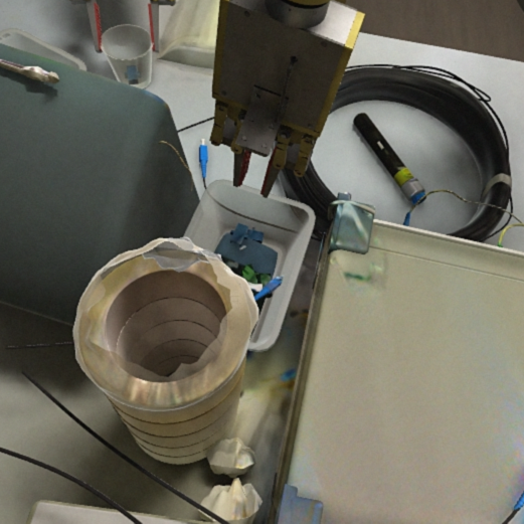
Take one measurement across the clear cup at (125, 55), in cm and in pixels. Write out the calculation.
Physical size ≈ 5.7 cm
Edge pixels: (104, 54), (151, 57)
Size in the image = √((151 − 104)² + (57 − 54)²) = 47 px
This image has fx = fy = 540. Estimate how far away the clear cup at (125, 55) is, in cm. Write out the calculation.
Distance from the camera = focal length × physical size ÷ size in the image = 540 × 5.7 ÷ 47 = 65.5 cm
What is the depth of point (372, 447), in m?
0.389
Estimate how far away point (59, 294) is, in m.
0.426
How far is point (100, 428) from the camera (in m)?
0.516
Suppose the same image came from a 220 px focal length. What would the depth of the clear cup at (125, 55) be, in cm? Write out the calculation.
Distance from the camera = focal length × physical size ÷ size in the image = 220 × 5.7 ÷ 47 = 26.7 cm
